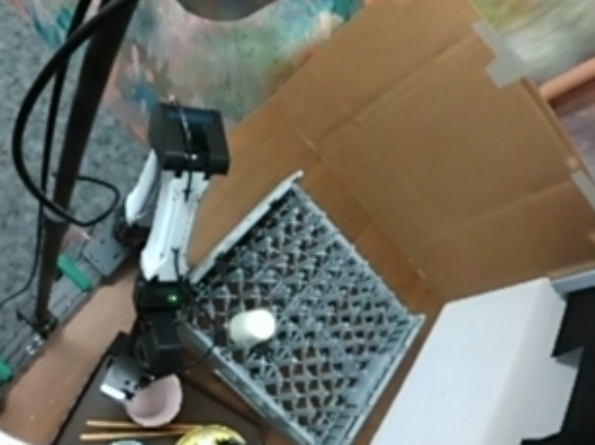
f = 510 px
farther from camera: the grey dishwasher rack at (x=391, y=348) or the white cup at (x=261, y=327)?
1) the white cup
2) the grey dishwasher rack
Answer: 2) the grey dishwasher rack
closer to camera: the spot at pixel (x=10, y=319) or the spot at pixel (x=319, y=300)?
1) the spot at pixel (x=319, y=300)
2) the spot at pixel (x=10, y=319)
Answer: 1) the spot at pixel (x=319, y=300)
Estimate depth: the spot at pixel (x=310, y=86).
1) 1.90 m
2) 1.24 m
3) 2.91 m
Answer: 2) 1.24 m
How far into the scene is the spot at pixel (x=428, y=146), counting from the camera?
1) 1.16 m
2) 0.53 m
Answer: 1) 1.16 m
How much distance separates the camera from the spot at pixel (x=90, y=370)?
1) 0.89 m
2) 1.93 m
Answer: 1) 0.89 m
Where along the depth axis is the spot at pixel (x=150, y=24), counting from the camera?
1) 0.32 m
2) 1.48 m
3) 0.69 m
Answer: 2) 1.48 m
